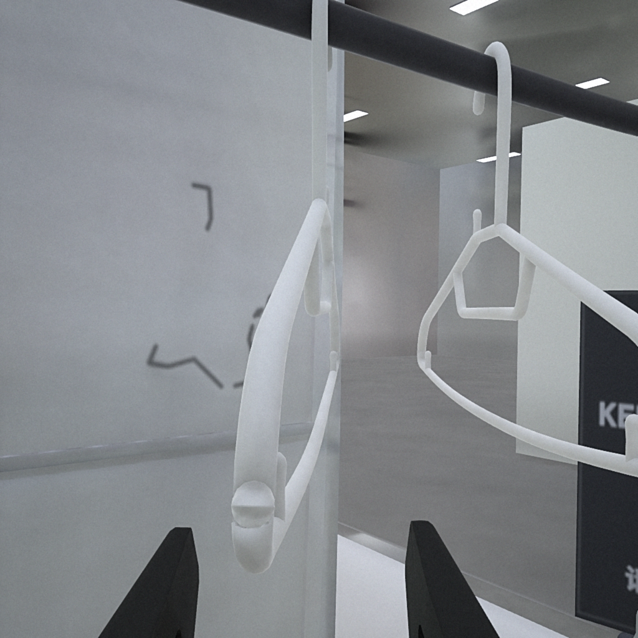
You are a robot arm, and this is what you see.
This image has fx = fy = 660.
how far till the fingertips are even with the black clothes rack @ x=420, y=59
10.6 inches
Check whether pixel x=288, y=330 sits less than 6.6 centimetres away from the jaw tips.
yes
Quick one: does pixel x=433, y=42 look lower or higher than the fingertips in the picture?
higher
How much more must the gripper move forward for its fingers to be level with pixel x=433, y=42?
10.8 inches
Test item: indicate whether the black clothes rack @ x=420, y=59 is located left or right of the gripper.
right
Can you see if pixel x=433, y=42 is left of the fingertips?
no
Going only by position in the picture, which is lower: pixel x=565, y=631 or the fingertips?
pixel x=565, y=631
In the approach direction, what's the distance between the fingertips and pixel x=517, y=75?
12.0 inches
